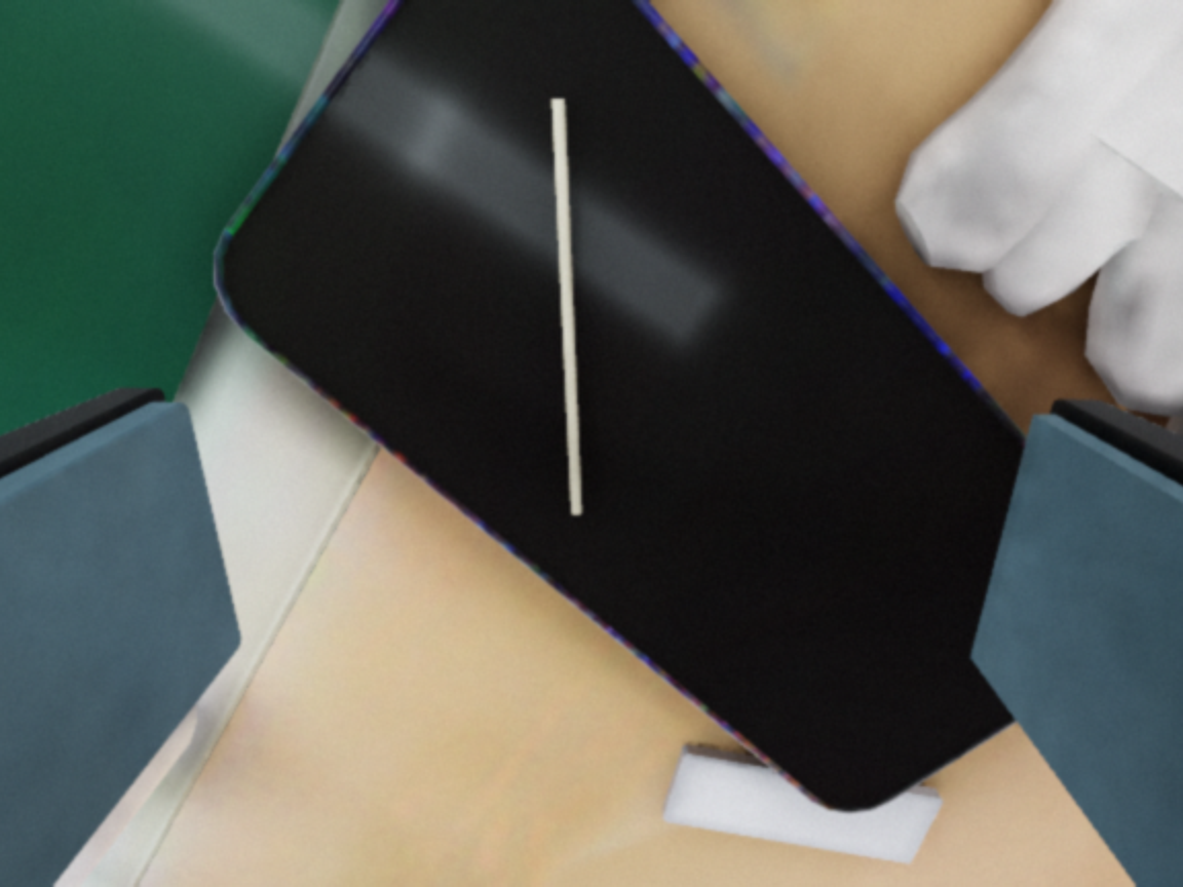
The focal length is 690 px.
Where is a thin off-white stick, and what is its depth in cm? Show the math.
Position in the image: (561, 161)
Endpoints: (558, 98), (575, 515)
Size in pixels = sqrt((575 - 558)^2 + (515 - 98)^2) = 417 px
Actual size: about 6.1 cm
Depth = focal length * actual size / size in pixels = 690 * 6.1 / 417 = 10.1 cm
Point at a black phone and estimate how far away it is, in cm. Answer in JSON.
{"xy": [826, 643], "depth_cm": 12.4}
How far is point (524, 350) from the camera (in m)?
0.11
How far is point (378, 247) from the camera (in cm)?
10.1
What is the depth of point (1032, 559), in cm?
6.4
